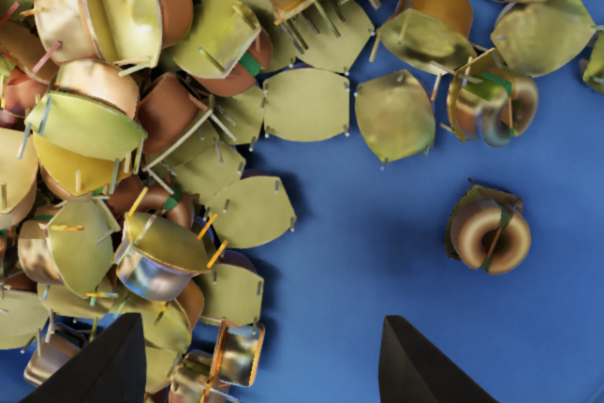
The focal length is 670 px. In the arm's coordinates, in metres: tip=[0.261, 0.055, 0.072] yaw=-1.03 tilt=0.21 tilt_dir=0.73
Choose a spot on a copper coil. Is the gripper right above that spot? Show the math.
Copper coil: at (471, 233)
Spot straight below the gripper: (280, 141)
Error right in the image ~ 0.069 m
Error up in the image ~ -0.026 m
Image right, in the arm's axes = (cos(yaw), sin(yaw)) = (cos(-1.03), sin(-1.03)) = (0.515, -0.857)
Image up, in the arm's axes = (-sin(yaw), cos(yaw)) = (0.857, 0.515)
Move = error right * image right + error up * image up = 0.069 * (0.515, -0.857) + (-0.026) * (0.857, 0.515) = (0.013, -0.073) m
Target = tip + move = (0.261, 0.055) + (0.013, -0.073) = (0.274, -0.018) m
Distance to move = sqrt(0.013**2 + (-0.073)**2) = 0.074 m
Lined up (within 0.02 m)? 0.074 >= 0.02, so no
